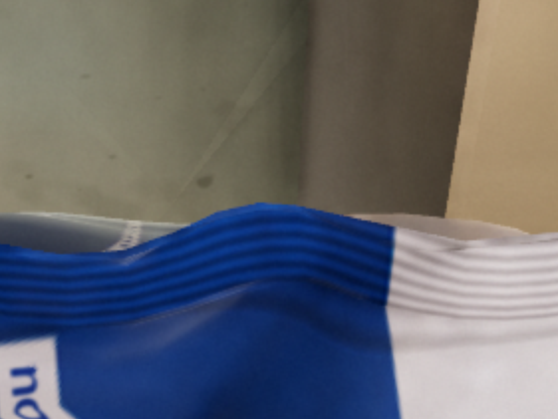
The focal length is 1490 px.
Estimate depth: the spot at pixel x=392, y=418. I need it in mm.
123 mm
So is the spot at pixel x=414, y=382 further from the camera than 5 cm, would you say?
yes
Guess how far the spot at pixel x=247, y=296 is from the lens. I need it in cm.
12.8 cm
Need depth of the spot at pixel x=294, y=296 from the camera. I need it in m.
0.128 m
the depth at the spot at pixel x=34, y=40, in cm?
29.8 cm
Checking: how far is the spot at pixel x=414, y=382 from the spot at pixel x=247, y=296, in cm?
1.6 cm
